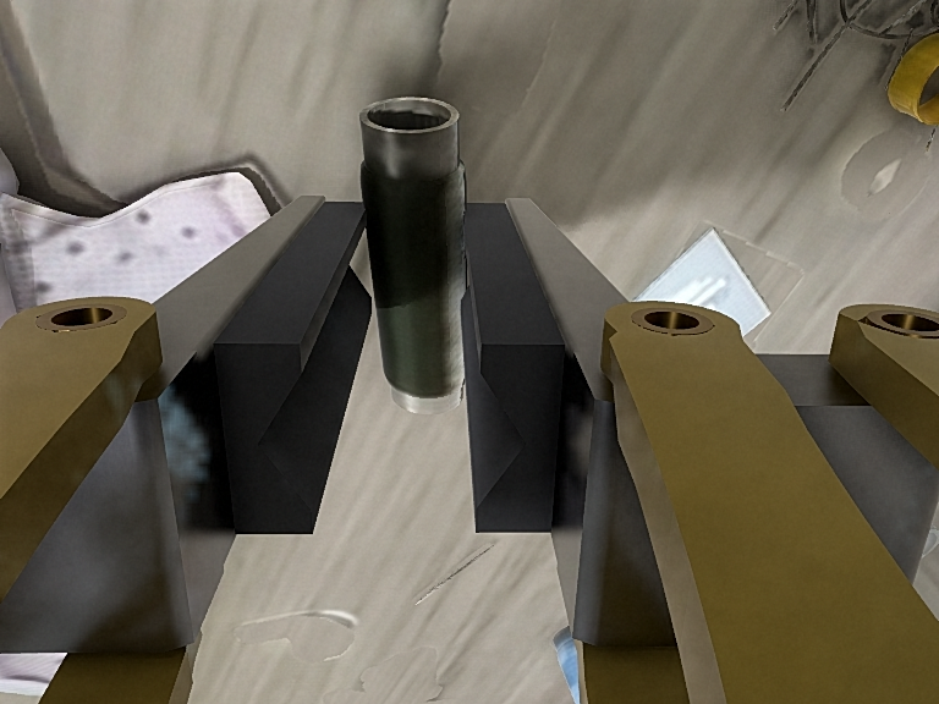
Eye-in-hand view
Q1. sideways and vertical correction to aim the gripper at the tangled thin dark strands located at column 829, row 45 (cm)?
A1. Right by 8.9 cm / up by 3.5 cm

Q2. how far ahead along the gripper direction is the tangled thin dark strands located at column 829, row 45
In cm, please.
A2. About 4.4 cm

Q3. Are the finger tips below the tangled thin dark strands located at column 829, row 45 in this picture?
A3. Yes

